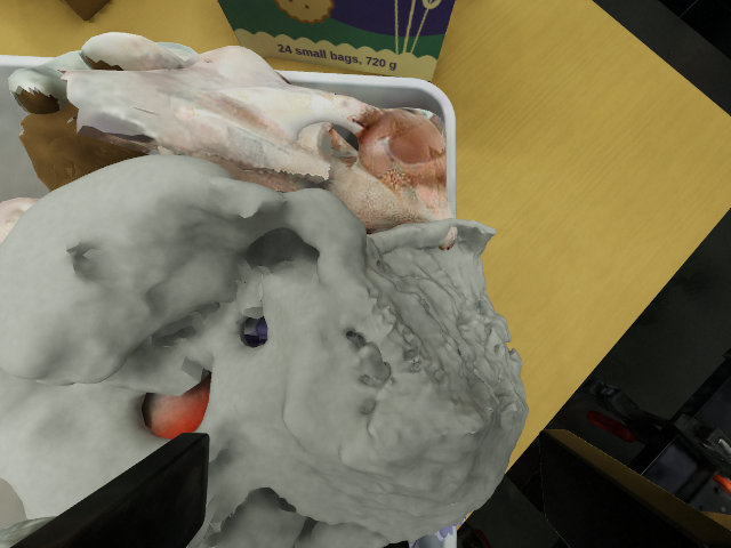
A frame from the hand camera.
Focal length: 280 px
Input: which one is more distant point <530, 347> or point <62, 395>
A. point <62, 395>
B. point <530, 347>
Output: B.
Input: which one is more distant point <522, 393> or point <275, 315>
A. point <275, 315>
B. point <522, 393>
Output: B.
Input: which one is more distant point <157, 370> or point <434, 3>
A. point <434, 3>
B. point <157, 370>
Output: A.
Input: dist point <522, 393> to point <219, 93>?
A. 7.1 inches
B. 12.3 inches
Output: A.
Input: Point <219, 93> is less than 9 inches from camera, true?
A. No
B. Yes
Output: B.
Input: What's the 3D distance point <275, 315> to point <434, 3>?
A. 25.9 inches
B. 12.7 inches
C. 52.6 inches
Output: B.
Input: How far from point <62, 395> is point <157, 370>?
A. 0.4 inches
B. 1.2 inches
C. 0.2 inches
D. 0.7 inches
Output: B.
